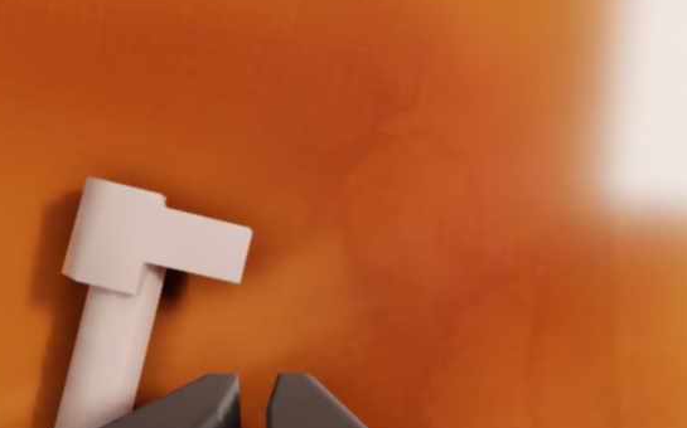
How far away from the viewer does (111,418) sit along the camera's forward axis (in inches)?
3.56

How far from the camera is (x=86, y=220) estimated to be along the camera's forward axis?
0.090 metres

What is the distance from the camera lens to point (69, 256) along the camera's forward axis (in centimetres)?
9.1

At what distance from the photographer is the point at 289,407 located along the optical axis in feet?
0.233

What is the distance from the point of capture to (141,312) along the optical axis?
0.299 feet

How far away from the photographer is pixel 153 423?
0.065 m

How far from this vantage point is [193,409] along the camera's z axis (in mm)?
70

